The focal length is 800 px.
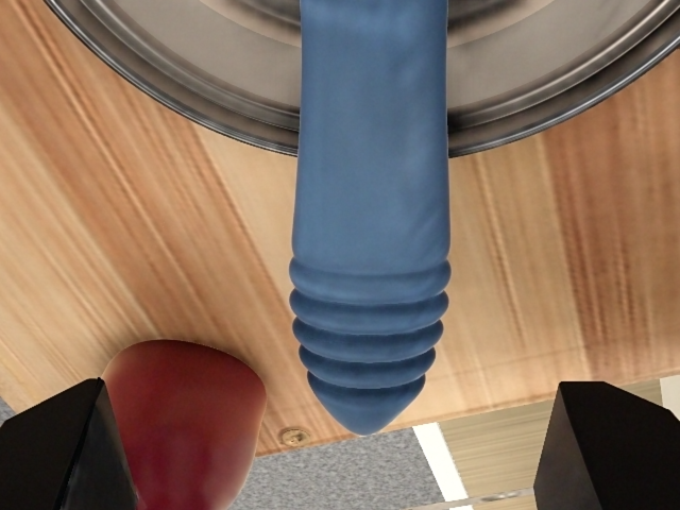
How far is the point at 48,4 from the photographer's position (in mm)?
98

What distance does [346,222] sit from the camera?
10.4 centimetres

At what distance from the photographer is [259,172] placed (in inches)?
5.98

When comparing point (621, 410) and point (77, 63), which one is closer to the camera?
point (621, 410)

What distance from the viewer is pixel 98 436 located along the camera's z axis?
89mm

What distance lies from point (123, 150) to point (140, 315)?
4.3 centimetres

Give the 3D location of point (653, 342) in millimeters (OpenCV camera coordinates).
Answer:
(71, 20, 181)

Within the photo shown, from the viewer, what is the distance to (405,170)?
10.1 cm

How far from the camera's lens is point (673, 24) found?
0.334 feet

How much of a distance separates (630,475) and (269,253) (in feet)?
0.321

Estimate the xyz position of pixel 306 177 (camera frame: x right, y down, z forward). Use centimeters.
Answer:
(-0.4, -1.0, 10.4)

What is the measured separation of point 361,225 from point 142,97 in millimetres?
59

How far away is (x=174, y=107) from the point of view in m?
0.107

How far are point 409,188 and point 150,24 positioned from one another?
42mm

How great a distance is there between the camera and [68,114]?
14.4cm

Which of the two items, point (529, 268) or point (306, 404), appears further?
point (306, 404)

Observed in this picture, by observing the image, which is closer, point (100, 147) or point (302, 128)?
point (302, 128)
